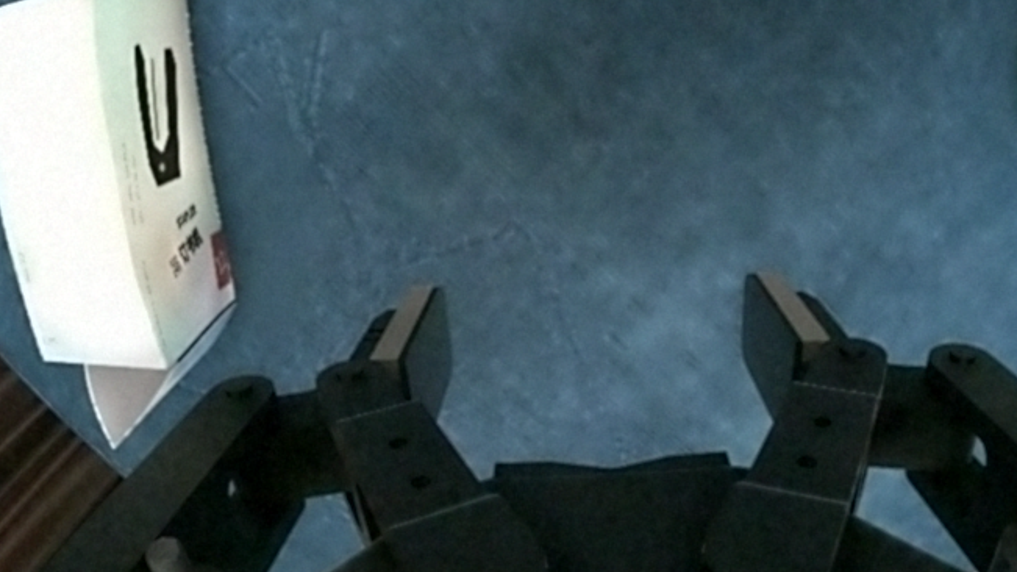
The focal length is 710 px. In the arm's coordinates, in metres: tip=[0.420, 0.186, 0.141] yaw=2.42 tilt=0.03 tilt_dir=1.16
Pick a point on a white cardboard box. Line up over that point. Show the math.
White cardboard box: at (110, 114)
Where the gripper would land: (584, 192)
Gap right in the picture ≈ -0.146 m
Gap up in the picture ≈ 0.049 m
Picture right, in the arm's axes = (cos(yaw), sin(yaw)) = (cos(2.42), sin(2.42)) = (-0.751, 0.661)
Picture up, in the arm's axes = (-sin(yaw), cos(yaw)) = (-0.661, -0.751)
Move = gap right × picture right + gap up × picture up = -0.146 × (-0.751, 0.661) + 0.049 × (-0.661, -0.751) = (0.077, -0.133) m
New position = tip + move = (0.420, 0.186) + (0.077, -0.133) = (0.497, 0.053) m
Length of the move = √(0.077² + (-0.133)²) = 0.154 m
Lined up already (within 0.02 m)? 0.154 ≥ 0.02, so no
